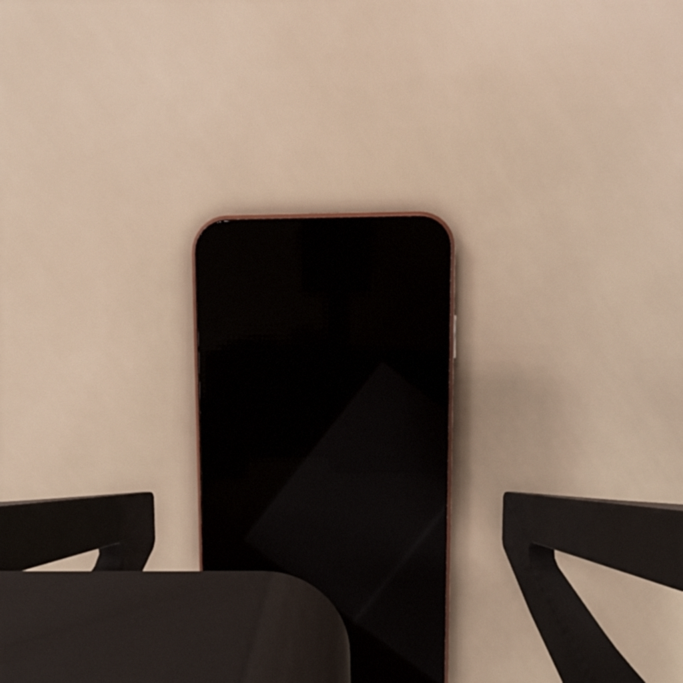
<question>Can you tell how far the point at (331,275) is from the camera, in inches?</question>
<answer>4.8 inches</answer>
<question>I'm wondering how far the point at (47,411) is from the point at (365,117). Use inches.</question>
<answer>5.5 inches</answer>
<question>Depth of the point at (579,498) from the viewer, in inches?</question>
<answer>3.0 inches</answer>
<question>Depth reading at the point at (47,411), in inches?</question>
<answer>5.3 inches</answer>
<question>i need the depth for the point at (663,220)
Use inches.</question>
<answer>5.1 inches</answer>
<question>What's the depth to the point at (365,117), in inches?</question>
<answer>5.0 inches</answer>
